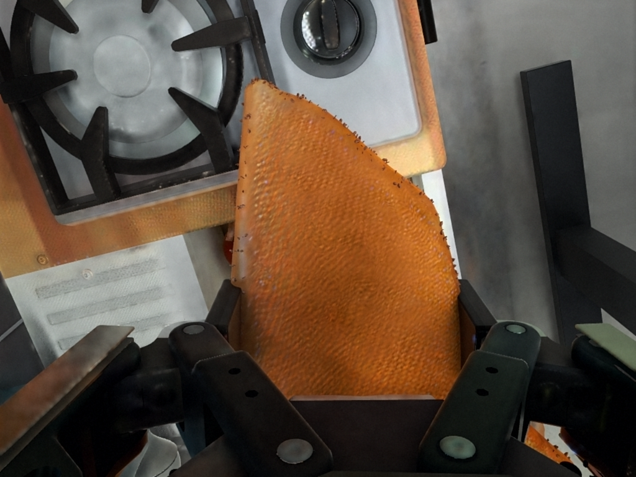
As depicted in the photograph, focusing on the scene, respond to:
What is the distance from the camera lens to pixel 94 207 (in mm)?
308

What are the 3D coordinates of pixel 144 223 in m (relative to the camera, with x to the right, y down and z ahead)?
(-0.104, -0.009, 0.330)

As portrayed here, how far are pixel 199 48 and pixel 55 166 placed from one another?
0.11 metres

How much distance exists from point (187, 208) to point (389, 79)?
13.8cm

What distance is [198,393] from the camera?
0.11 metres

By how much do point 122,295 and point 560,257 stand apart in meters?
0.76

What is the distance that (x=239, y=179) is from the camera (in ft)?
0.57

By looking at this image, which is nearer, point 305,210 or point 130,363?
point 130,363

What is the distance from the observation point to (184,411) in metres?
0.13

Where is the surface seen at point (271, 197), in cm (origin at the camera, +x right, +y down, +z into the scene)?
(-1.4, -1.3, 16.8)

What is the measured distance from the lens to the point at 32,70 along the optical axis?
28.0 cm

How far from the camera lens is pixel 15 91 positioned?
0.898ft

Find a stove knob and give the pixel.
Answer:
[331,31]

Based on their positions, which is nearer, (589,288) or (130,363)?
(130,363)

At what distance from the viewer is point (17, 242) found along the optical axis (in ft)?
1.09

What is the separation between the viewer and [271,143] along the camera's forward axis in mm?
172

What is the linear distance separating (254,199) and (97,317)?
22.3 cm

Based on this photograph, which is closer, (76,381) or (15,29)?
(76,381)
